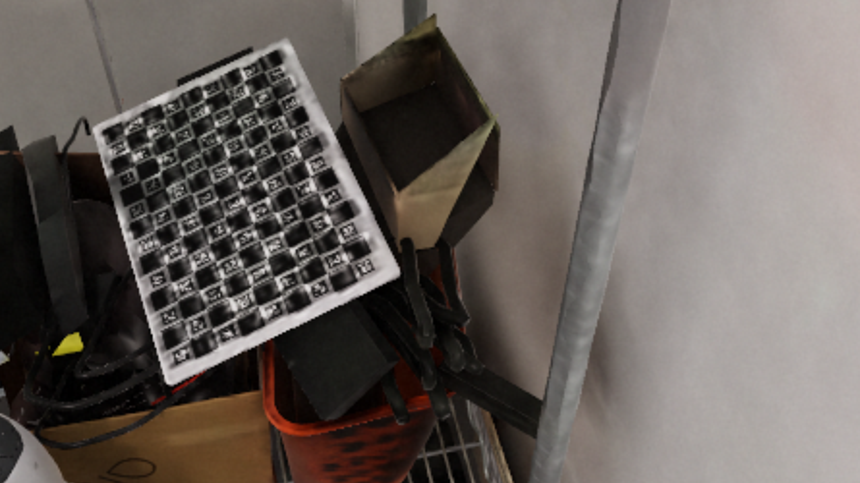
Query: For my lab report, what is the width of the checkerboard panel?
Result: around 198 mm
Query: Find the distance between the checkerboard panel and the camera.
Result: around 905 mm
